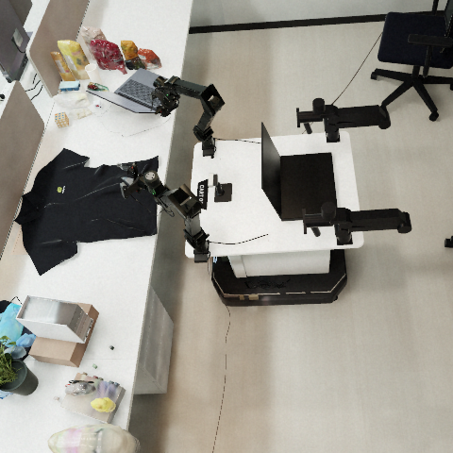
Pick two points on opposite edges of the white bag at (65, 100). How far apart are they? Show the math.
Physical span ≈ 19.9 cm
Edges: (53, 100), (88, 100)
Span in pixels = 88 − 53 = 35 px
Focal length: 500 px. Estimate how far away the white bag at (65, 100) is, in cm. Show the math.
Depth = focal length × physical span ÷ span in pixels = 500 × 19.9 ÷ 35 = 284.3 cm
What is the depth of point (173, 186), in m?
3.416
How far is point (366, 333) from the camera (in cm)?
275.1
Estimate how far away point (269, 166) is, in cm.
223.4
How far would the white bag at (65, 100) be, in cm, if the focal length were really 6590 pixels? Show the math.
Depth = focal length × physical span ÷ span in pixels = 6590 × 19.9 ÷ 35 = 3746.9 cm
